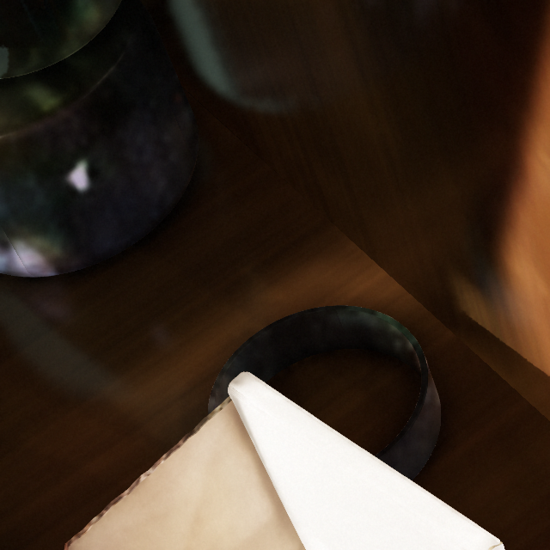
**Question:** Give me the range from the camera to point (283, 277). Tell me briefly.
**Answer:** The scene depth at point (283, 277) is 530mm.

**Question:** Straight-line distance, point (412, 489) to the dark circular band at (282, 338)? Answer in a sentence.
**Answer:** distance from point (412, 489) to the dark circular band at (282, 338) is roughly 144mm

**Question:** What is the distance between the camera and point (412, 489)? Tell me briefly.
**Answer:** In camera coordinates, point (412, 489) has a depth of 356mm.

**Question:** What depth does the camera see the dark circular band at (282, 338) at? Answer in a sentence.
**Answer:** Along the camera's viewing axis, the dark circular band at (282, 338) is 495mm out.

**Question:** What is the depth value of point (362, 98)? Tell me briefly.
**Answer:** The z-distance from the camera to point (362, 98) is 441mm.

